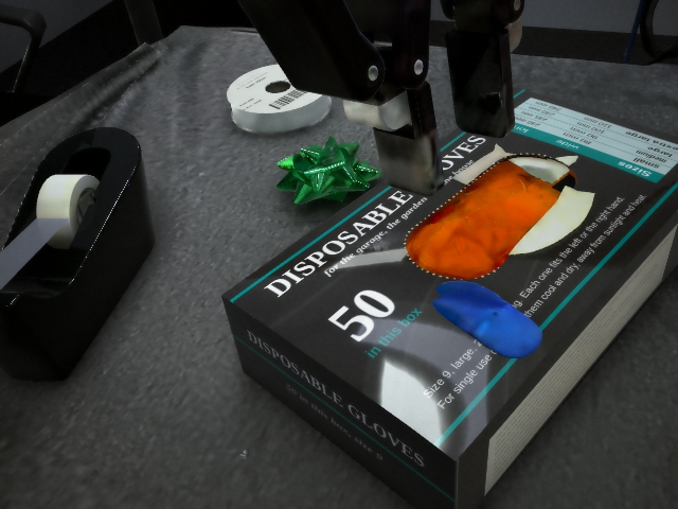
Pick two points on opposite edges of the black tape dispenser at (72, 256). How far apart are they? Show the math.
True size ≈ 15.5 cm
Edge pixels: (19, 379), (128, 131)
Size in the image = sqrt((128 - 19)^2 + (379 - 131)^2) = 271 px
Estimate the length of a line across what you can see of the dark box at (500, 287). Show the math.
True size ≈ 13.8 cm
Edge pixels: (376, 185), (594, 365)
Size in the image = sqrt((594 - 376)^2 + (365 - 185)^2) = 283 px
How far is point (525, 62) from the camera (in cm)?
57.4
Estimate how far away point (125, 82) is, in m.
0.601
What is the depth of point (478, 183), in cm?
35.6
